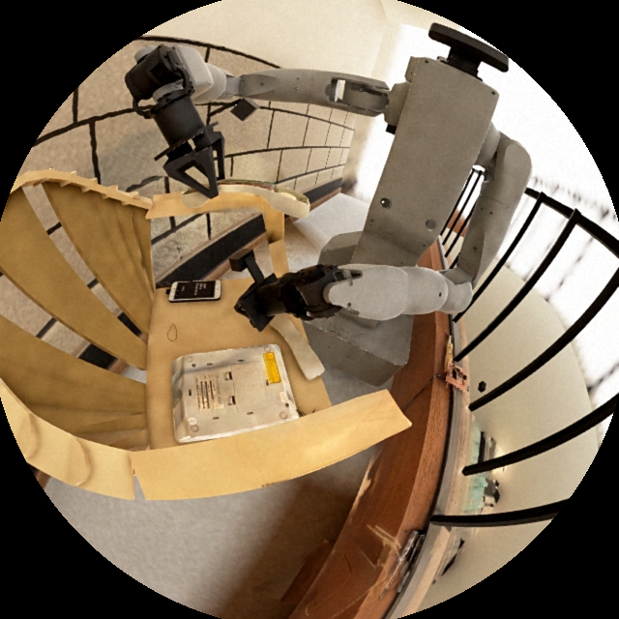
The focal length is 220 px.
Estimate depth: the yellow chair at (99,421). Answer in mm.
171 millimeters

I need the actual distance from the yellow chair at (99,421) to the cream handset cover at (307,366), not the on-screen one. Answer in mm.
396 millimeters

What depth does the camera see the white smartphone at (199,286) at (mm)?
547 millimeters

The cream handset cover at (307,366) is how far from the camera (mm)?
455 millimeters

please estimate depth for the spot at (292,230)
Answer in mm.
1696 millimeters

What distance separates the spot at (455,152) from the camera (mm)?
309 millimeters

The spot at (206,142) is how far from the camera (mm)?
205 millimeters

